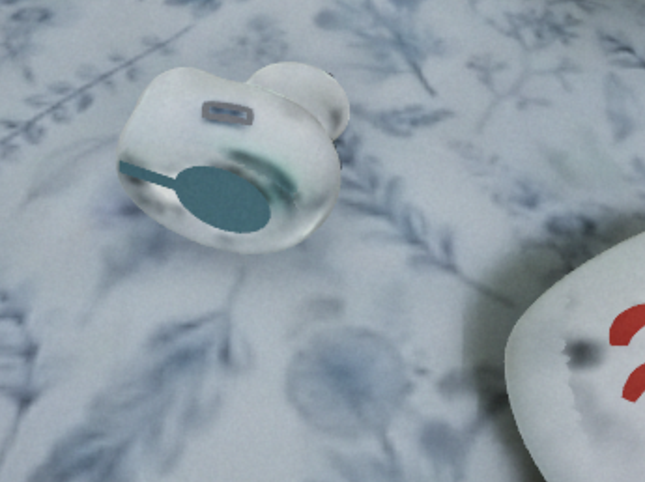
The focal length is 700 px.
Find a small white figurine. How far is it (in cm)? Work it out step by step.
Position in the image: (255, 195)
Edges: (115, 157), (338, 157)
Apparent size = 338 - 115 = 223 px
Physical size: about 5.6 cm
Depth = focal length * physical size / apparent size = 700 * 5.6 / 223 = 17.6 cm
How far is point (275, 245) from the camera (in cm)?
17.7
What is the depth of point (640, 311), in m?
0.132
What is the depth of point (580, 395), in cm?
12.8
